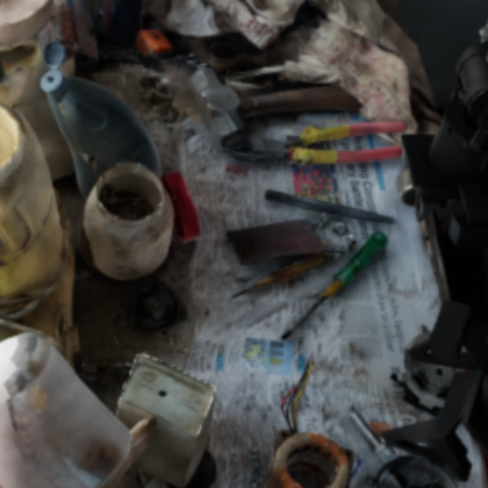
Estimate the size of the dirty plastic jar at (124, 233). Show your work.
Physical span ≈ 12.3 cm
Endpoints: (113, 278), (141, 165)
Apparent span = √((141 - 113)² + (278 - 165)²) = 116 px
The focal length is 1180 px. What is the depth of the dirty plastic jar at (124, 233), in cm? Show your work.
Distance from the camera = focal length · physical span / apparent span = 1180 · 12.3 / 116 = 125.1 cm
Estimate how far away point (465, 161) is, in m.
1.185
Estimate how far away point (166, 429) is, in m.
1.056
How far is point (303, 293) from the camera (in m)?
1.276
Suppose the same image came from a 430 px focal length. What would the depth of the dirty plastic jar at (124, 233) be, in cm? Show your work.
Distance from the camera = focal length · physical span / apparent span = 430 · 12.3 / 116 = 45.6 cm
